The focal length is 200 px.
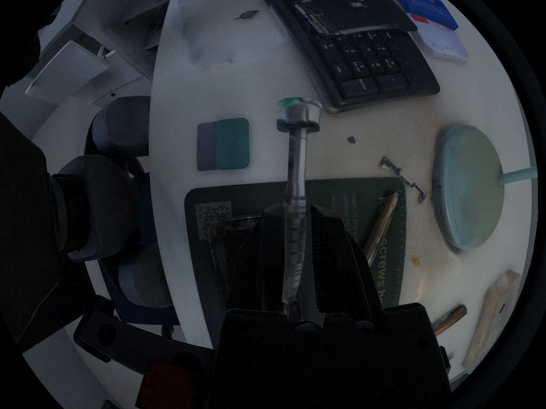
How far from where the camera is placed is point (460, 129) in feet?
0.441

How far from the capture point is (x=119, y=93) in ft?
2.278

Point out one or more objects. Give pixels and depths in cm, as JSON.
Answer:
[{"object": "long silver screwdriver", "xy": [289, 118], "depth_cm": 8.5}, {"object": "black keyboard", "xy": [375, 77], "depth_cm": 13.7}, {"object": "metal bracket strip", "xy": [383, 162], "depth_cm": 15.8}]

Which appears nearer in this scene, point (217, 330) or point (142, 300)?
point (217, 330)

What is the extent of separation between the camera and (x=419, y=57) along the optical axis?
13.6cm

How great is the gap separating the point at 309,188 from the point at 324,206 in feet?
0.067

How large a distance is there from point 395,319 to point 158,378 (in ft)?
0.132

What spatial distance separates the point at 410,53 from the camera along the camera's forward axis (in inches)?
5.40

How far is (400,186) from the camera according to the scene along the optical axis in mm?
158

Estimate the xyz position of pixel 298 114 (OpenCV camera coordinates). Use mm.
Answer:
(11, -40, 84)

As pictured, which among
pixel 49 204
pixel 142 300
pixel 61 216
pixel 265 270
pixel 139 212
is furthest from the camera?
pixel 139 212

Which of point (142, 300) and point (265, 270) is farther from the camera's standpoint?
point (142, 300)

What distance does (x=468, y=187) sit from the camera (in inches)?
5.24

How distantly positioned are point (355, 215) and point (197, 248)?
14.5cm

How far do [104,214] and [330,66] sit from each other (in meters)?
0.279

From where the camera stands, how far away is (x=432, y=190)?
155mm

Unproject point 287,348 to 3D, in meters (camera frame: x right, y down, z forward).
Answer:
(0.002, 0.019, 0.022)

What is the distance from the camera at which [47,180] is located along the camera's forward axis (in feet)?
0.323
